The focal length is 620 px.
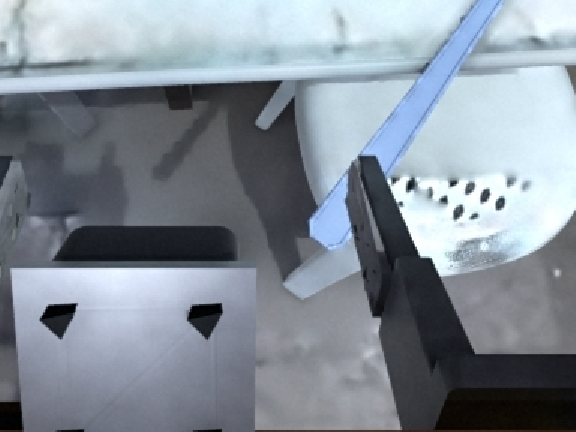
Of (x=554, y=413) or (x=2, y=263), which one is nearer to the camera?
(x=554, y=413)

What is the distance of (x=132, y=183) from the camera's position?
103.5 centimetres

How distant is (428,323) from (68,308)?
0.072 m

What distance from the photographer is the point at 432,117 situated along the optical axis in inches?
25.28

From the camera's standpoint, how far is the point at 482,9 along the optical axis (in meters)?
0.359

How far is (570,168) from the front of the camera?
648 mm

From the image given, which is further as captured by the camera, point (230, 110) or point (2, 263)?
point (230, 110)

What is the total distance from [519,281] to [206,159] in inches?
21.95

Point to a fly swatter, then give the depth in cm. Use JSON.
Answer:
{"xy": [441, 72], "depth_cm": 35.1}

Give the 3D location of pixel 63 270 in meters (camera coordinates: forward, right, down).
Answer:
(0.067, -0.025, 0.006)

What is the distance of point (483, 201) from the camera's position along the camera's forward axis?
63.5 cm

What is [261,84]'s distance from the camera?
3.548 ft

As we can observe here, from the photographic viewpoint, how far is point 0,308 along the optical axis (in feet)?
3.240

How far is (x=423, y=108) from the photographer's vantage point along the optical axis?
1.139 feet

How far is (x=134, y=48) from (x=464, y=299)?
2.786 ft

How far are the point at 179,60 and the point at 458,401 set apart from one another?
27.8cm

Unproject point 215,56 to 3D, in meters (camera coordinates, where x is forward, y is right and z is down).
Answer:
(0.344, -0.042, -0.092)

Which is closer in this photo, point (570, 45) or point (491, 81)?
point (570, 45)
